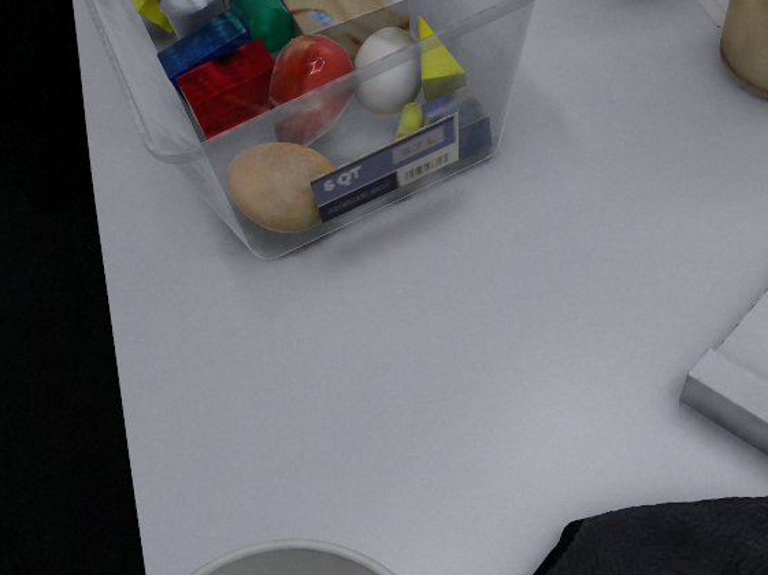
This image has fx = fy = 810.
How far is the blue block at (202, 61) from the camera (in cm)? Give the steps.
Real size ≈ 5.6 cm
Edge pixels: (171, 82), (247, 33)
Size in pixels = √((247 - 171)² + (82 - 33)²) = 90 px
Depth = focal length × real size / size in pixels = 810 × 5.6 / 90 = 50.4 cm
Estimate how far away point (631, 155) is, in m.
0.441
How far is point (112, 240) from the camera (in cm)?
48.3
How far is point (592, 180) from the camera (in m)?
0.438
